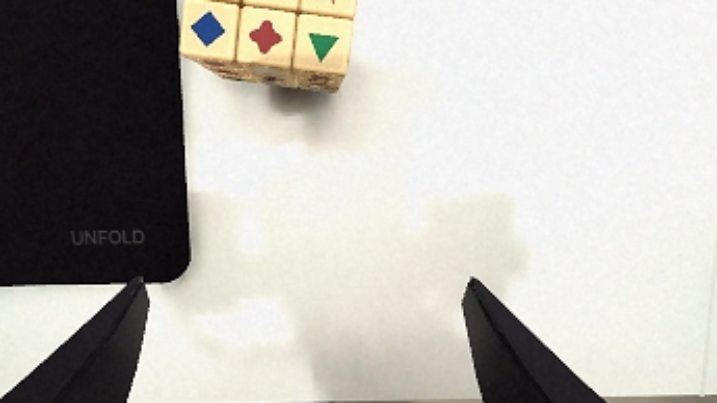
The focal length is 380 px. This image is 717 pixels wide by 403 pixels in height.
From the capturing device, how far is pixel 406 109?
0.186 metres

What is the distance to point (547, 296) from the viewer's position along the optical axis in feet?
0.699

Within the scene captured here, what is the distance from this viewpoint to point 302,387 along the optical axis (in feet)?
0.680

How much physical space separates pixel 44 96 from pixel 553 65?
0.805 ft

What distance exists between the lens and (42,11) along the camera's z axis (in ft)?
0.497

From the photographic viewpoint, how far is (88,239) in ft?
0.571

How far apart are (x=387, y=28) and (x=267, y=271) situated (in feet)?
0.443

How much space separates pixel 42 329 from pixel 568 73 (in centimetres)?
29.6

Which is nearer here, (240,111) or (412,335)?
(240,111)

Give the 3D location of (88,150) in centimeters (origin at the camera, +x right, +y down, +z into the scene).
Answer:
(-13.1, -2.5, 16.6)

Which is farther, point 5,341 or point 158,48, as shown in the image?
point 5,341

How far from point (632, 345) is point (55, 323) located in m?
0.304

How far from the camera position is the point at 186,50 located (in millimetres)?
116

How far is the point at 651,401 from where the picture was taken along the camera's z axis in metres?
1.161

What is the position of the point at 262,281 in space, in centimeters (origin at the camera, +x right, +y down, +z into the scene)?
(-5.1, 4.0, 19.4)

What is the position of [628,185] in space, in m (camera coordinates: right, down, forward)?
(0.134, -0.010, 0.207)

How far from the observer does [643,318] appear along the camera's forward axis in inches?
8.73

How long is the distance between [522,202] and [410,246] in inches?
2.39

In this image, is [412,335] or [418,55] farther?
[412,335]

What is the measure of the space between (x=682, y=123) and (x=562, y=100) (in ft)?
0.203

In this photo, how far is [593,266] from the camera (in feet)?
0.699
